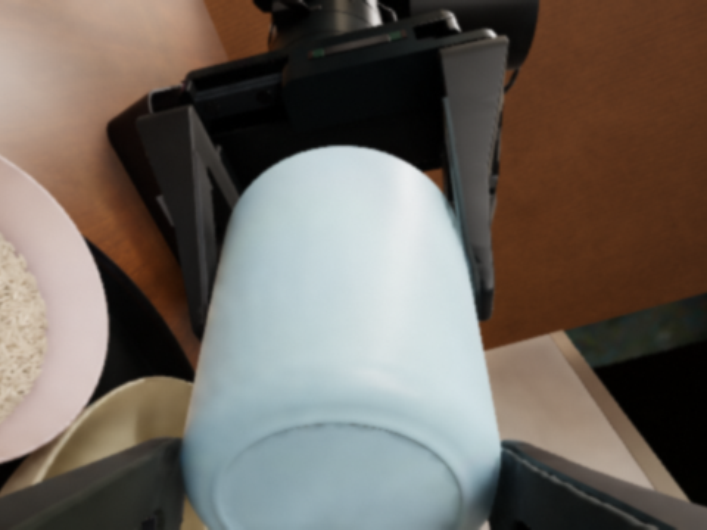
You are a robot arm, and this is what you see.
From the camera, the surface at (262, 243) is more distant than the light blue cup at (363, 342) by 2.9 cm.
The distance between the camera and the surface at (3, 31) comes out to 28.2 cm.
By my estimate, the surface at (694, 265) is 84.1 cm from the camera.
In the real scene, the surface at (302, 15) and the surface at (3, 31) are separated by 22.0 cm, point to point.
